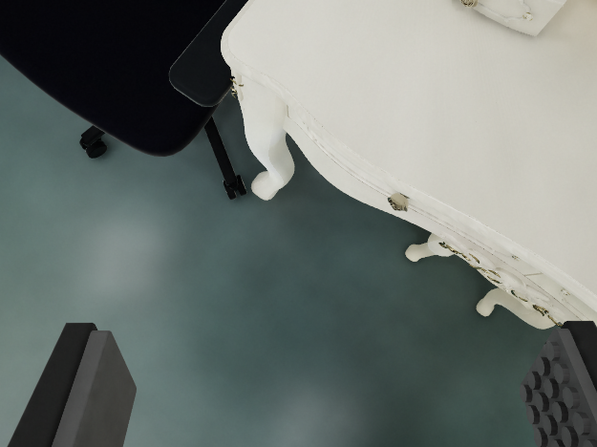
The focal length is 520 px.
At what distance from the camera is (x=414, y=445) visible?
1.271 meters

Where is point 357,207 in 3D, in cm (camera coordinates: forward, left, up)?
(136.1, -15.6, 4.2)

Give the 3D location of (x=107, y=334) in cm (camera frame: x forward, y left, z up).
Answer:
(8.4, 3.1, -1.8)

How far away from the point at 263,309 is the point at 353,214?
0.343 metres

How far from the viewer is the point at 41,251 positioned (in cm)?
135.5

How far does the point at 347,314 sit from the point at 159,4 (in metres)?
0.830

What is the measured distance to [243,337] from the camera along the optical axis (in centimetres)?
131.5

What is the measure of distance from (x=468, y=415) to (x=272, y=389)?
1.612 ft

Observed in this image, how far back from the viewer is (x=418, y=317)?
4.319 feet

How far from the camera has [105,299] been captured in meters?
1.334

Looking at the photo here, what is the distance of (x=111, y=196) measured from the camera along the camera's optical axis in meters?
1.374

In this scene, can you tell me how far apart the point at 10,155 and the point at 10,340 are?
49.1 centimetres

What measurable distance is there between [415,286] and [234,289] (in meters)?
0.469

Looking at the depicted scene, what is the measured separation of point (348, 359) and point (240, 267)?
36.1 cm

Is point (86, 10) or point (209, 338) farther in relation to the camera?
point (209, 338)

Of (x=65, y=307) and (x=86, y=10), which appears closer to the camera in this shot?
(x=86, y=10)

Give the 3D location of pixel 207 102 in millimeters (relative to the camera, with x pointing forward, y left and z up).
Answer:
(752, 132, 176)

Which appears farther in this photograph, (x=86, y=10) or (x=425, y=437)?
(x=425, y=437)

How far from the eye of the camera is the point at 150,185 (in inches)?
54.22

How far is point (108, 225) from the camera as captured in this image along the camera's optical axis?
4.471ft

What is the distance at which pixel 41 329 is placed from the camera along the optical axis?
52.19 inches
